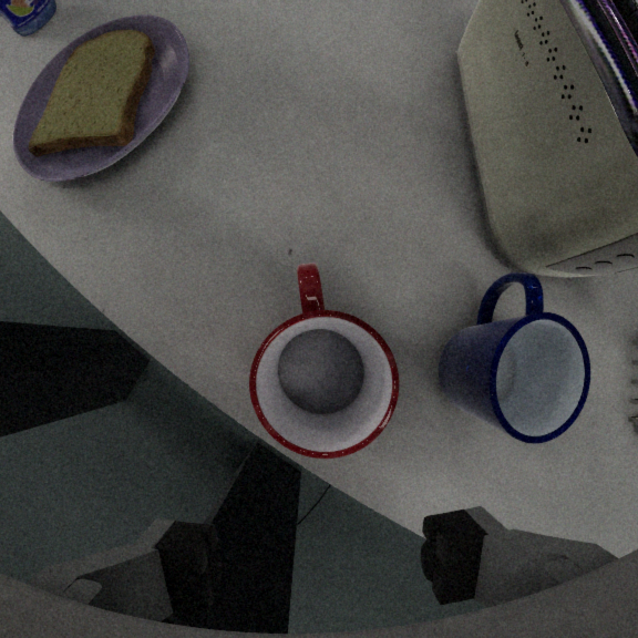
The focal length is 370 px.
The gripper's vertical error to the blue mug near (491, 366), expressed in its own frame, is 0.038 m up.
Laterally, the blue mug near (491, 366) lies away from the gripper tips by 0.092 m to the right.
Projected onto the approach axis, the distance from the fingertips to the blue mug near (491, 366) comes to 0.094 m.
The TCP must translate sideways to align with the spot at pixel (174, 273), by 0.109 m to the left.
